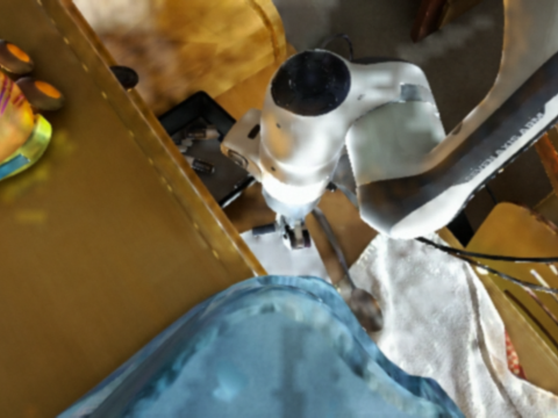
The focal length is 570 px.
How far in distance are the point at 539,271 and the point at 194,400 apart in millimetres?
739

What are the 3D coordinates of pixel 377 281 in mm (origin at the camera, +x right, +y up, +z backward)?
(140, -104, -821)

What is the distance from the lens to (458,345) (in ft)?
2.632

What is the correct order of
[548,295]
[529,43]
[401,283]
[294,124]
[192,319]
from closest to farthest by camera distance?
[192,319]
[529,43]
[294,124]
[401,283]
[548,295]

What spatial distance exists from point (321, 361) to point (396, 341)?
1.753 ft

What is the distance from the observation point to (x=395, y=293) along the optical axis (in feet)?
2.719

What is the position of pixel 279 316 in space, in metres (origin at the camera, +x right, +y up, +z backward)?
(0.000, -0.057, -0.305)

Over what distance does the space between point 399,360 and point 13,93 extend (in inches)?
23.78

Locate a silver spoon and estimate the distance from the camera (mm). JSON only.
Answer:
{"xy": [359, 304], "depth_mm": 824}

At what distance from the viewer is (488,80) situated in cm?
184.7

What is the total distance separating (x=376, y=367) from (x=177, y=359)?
0.107 m

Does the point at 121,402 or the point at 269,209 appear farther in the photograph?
the point at 269,209

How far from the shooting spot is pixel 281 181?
607 millimetres

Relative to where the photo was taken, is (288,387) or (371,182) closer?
(288,387)

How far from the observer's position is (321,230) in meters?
0.867

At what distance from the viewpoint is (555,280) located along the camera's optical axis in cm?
86.7

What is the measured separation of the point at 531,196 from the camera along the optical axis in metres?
1.714

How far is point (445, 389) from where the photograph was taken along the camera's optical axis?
31.03 inches
